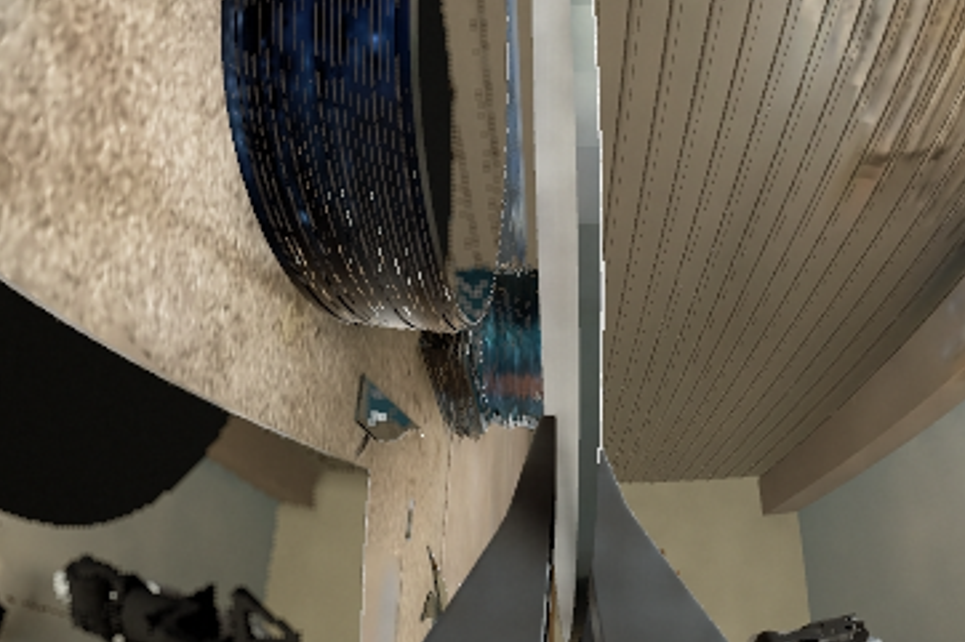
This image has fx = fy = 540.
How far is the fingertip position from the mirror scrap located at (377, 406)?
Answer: It measures 222 mm.
